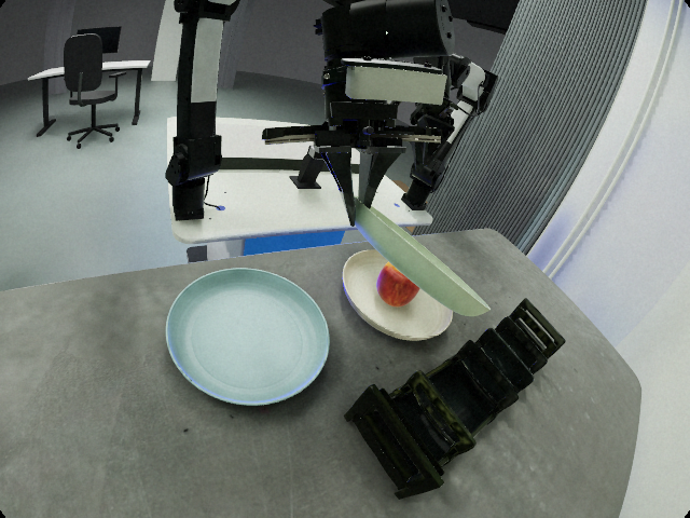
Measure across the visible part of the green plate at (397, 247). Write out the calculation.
Real size ~ 15.1 cm
Opposite edges: (355, 210), (477, 315)
Apparent size = sqrt((477 - 355)**2 + (315 - 210)**2) = 161 px
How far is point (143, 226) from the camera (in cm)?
145.9
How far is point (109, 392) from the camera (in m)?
0.219
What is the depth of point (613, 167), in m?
0.946
